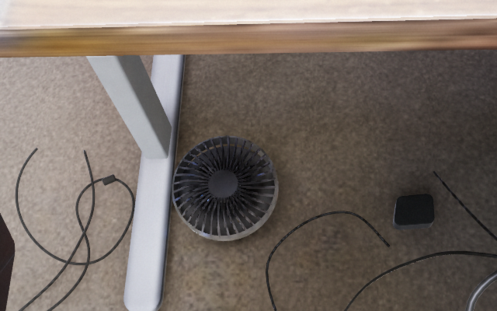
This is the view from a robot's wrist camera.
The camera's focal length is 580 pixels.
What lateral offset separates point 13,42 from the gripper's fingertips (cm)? Left 12.8 centimetres
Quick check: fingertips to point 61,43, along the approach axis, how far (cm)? 18.5 centimetres
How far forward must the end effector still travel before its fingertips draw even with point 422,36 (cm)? 16.8 centimetres
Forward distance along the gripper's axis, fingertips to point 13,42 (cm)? 18.7 centimetres
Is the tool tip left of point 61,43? No
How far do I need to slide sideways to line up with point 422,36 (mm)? Right 77 millimetres
